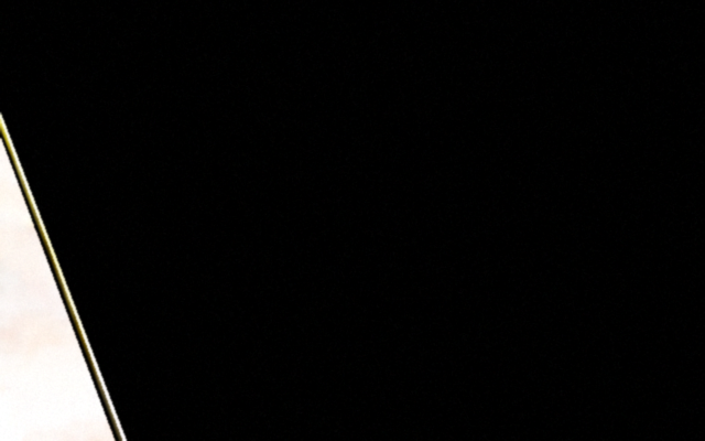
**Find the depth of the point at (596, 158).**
roughly 16.9 cm

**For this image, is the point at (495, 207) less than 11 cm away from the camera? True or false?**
false

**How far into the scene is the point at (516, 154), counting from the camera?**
roughly 19.3 cm

